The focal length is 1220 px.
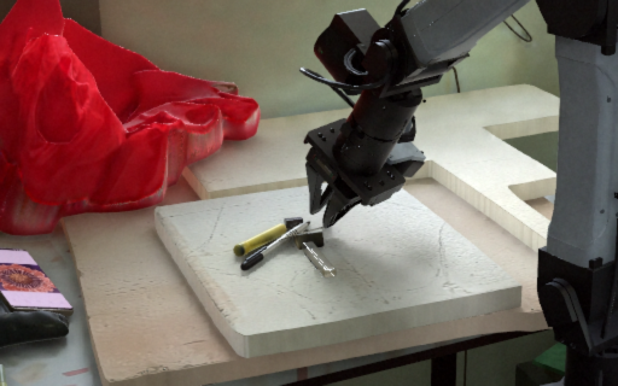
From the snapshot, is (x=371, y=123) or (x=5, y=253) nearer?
(x=371, y=123)

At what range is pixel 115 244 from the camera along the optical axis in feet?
4.625

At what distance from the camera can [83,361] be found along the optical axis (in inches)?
47.43

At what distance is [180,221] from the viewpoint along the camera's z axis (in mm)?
1405

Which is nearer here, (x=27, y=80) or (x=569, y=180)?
(x=569, y=180)

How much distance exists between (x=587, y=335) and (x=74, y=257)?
61.7 cm

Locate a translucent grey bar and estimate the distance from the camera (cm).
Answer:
(312, 250), 130.2 cm

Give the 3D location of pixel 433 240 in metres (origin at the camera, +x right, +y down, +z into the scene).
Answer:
(0.137, 0.052, 1.341)

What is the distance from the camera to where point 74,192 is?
1468mm

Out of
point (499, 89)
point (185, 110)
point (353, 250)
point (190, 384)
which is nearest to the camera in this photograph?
point (190, 384)

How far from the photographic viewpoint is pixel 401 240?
1.343 m

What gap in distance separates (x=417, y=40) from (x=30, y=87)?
0.517 meters

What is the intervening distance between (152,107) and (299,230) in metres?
0.356

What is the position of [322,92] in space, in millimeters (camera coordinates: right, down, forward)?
(20, -148, 1790)

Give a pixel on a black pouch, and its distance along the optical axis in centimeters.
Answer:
(19, 331), 122.0 centimeters

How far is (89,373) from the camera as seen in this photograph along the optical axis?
118.3 centimetres

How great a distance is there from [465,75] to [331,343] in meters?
0.804

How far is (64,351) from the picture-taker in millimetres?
1224

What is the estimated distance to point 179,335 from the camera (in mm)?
1203
